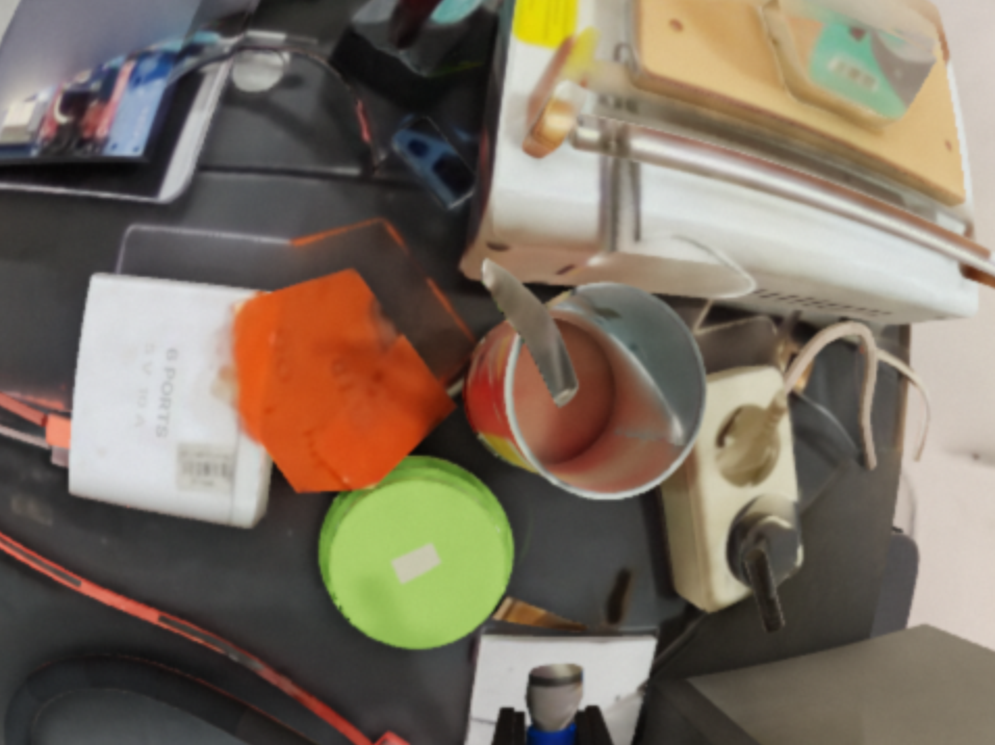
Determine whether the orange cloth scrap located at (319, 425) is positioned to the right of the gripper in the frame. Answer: No
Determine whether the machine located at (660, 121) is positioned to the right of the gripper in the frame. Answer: Yes
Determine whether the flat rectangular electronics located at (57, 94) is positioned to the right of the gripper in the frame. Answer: No
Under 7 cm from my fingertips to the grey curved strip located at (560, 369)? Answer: No
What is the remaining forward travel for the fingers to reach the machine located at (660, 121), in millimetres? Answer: Measured along the approach axis, the fingertips are short of the machine located at (660, 121) by 49 mm.
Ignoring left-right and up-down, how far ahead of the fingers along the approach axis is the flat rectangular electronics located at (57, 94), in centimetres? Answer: To be level with the flat rectangular electronics located at (57, 94), the gripper must still advance 3.1 cm.
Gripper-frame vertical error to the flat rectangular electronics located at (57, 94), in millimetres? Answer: The TCP, moving up or down in the gripper frame to center on the flat rectangular electronics located at (57, 94), needs to go 241 mm up.
